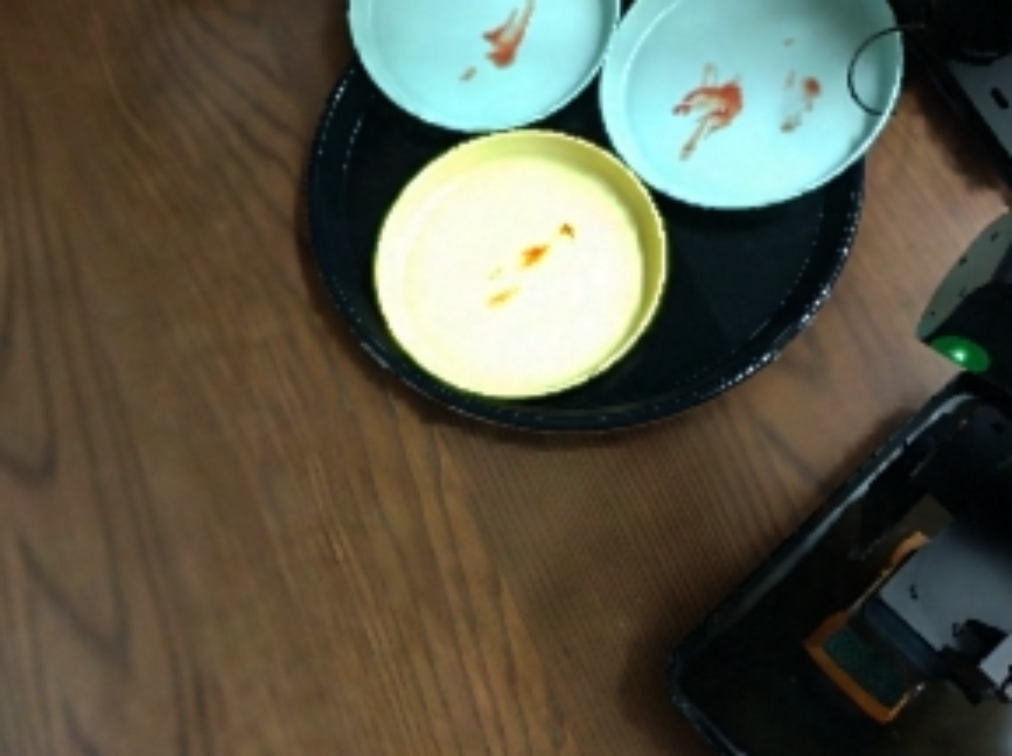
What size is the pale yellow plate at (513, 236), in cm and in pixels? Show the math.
Physical size ≈ 18.5 cm
Opposite edges: (379, 262), (665, 262)
Size in the image = 665 − 379 = 286 px
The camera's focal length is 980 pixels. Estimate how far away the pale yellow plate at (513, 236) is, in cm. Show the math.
Distance = focal length × physical size ÷ size in the image = 980 × 18.5 ÷ 286 = 63.4 cm
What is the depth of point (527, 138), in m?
0.649
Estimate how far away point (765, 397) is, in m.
0.601
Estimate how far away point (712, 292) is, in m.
0.621
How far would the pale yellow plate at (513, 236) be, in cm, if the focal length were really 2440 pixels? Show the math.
Distance = focal length × physical size ÷ size in the image = 2440 × 18.5 ÷ 286 = 157.8 cm
